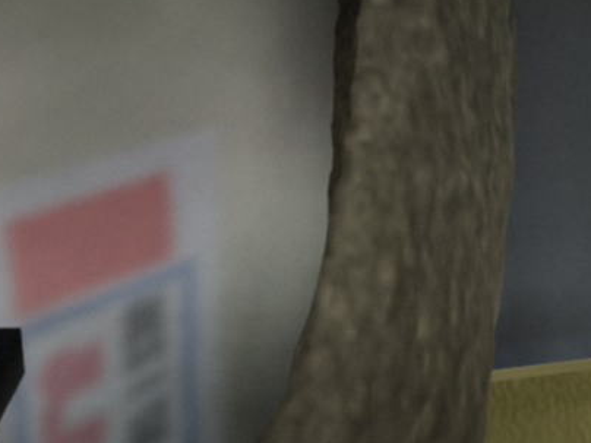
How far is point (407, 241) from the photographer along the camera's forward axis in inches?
4.41

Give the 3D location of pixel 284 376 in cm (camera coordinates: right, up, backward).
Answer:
(-0.1, -1.9, -15.9)

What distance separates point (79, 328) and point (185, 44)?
0.038 metres

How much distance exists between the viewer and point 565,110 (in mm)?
190

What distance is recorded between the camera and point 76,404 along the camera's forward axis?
0.502 ft

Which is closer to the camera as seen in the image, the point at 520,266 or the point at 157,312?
the point at 157,312

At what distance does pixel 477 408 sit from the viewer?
12.5 cm

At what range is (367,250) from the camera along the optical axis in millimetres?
109

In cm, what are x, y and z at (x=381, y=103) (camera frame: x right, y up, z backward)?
(0.7, 1.0, -11.3)

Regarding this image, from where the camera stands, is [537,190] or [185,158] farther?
[537,190]

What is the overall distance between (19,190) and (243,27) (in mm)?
35

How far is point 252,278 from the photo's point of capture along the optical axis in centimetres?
16.0

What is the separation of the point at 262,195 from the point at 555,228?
0.048m

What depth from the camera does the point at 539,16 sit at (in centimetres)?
19.4

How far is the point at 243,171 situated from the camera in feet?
0.530

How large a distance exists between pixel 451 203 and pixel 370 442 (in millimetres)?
24

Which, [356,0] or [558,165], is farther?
[558,165]

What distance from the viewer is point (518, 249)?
0.609 feet

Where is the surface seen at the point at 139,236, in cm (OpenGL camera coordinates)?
(-1.9, -0.2, -15.7)

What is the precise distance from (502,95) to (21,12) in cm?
6.3
